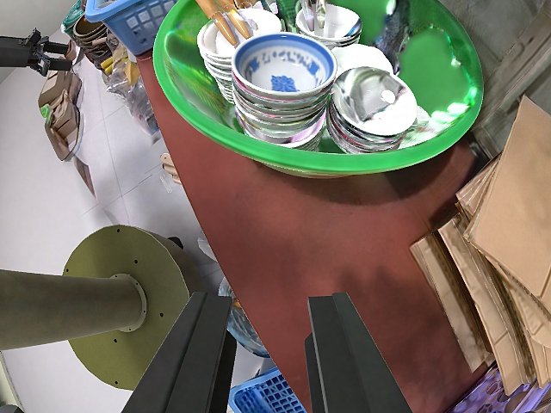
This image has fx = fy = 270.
the white bowls at (353, 105) camera depth ... 27 cm.
point (283, 122) camera distance ... 21 cm.
the small white bowl at (209, 37) depth value ... 25 cm.
Euclidean point (250, 406)–the white bowls at (353, 105) ... 77 cm.
real distance point (336, 297) to the small white bowl at (209, 37) ... 29 cm.
3D distance between point (333, 48) and point (268, 27) ... 10 cm.
